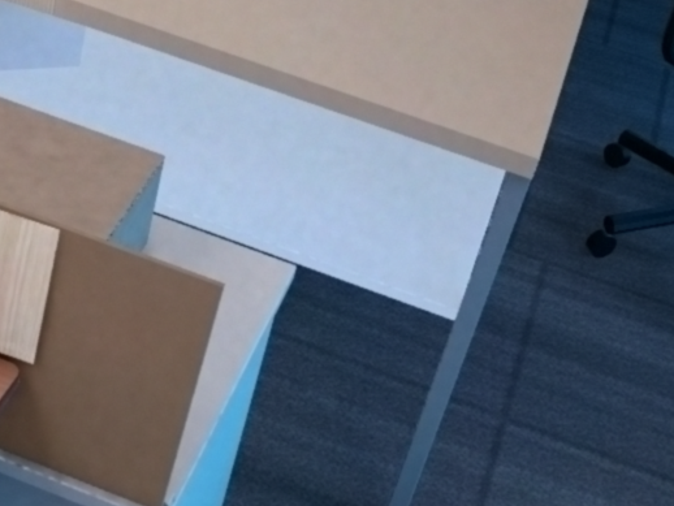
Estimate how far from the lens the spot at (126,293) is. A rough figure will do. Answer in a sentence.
From the lens, the spot at (126,293) is about 148 cm away.
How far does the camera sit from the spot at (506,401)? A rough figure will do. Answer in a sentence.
The z-distance from the camera to the spot at (506,401) is 276 cm.
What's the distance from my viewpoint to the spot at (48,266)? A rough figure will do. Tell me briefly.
The depth at the spot at (48,266) is 148 cm.
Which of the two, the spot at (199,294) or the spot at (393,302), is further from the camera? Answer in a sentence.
Between the spot at (199,294) and the spot at (393,302), the more distant from the lens is the spot at (393,302).
